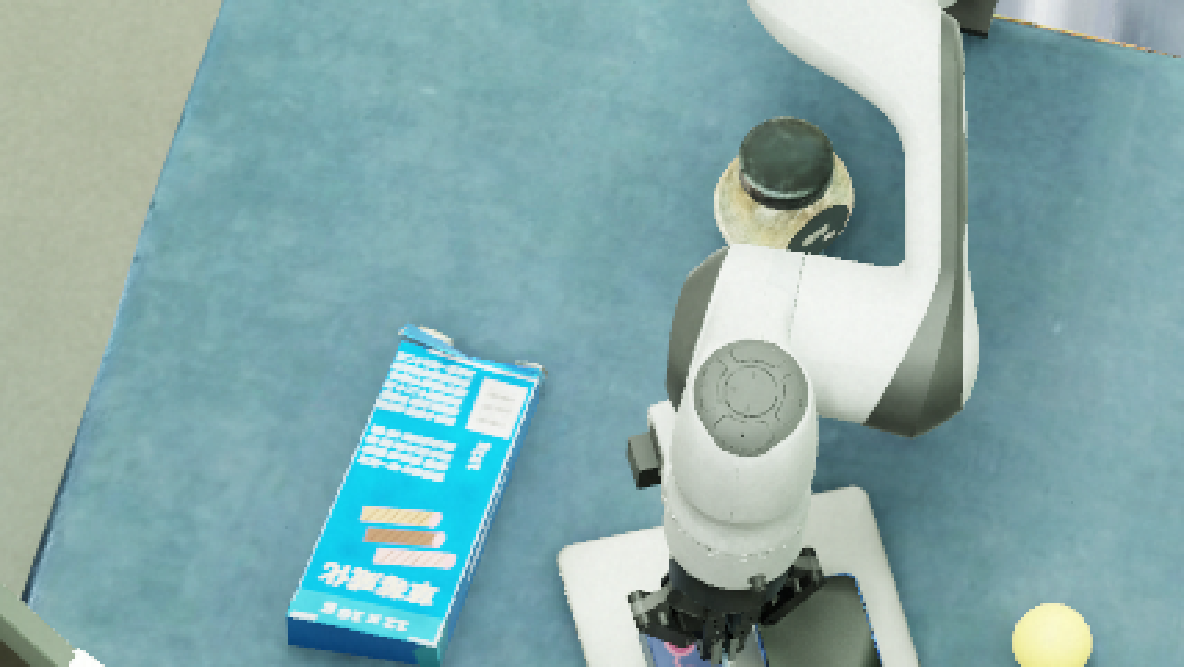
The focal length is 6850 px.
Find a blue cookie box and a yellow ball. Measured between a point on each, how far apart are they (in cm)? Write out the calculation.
Blue cookie box: at (402, 471), depth ≈ 452.1 cm
Yellow ball: at (1052, 646), depth ≈ 444.4 cm
Gap in the image plane ≈ 43.6 cm
Depth gap = 452.1 - 444.4 = 7.7 cm
Distance = √(gap in the image plane² + depth gap²) = √(43.6² + 7.7²) = 44.3 cm
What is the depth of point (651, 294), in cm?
462.8
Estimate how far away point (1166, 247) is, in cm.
463.4
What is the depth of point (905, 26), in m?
4.073
